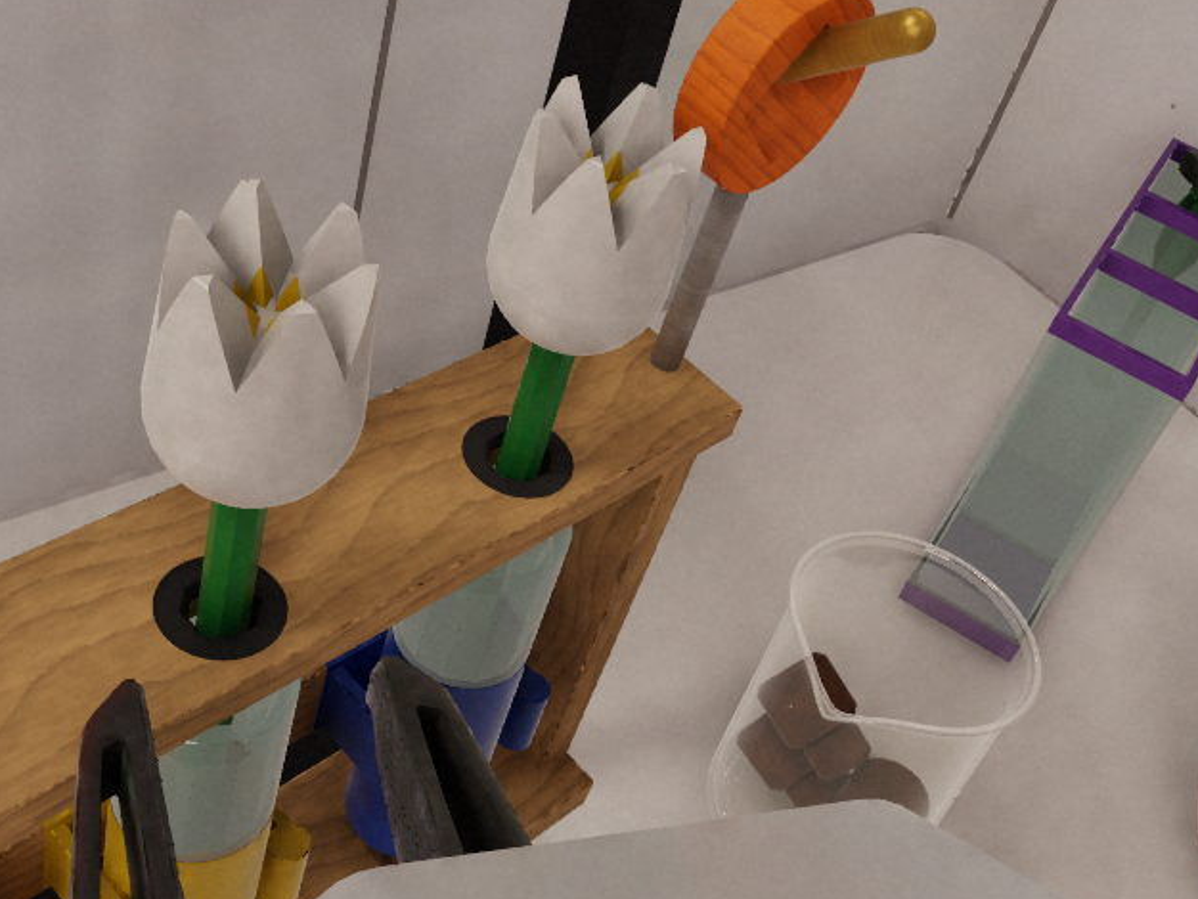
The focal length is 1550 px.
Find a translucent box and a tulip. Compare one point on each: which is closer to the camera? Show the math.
Translucent box: at (1068, 429), depth ≈ 55.1 cm
Tulip: at (278, 350), depth ≈ 18.0 cm
Comparison: 18.0 < 55.1
Answer: tulip
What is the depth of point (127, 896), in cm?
26.8
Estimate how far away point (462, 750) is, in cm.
19.4
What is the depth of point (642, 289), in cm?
22.9
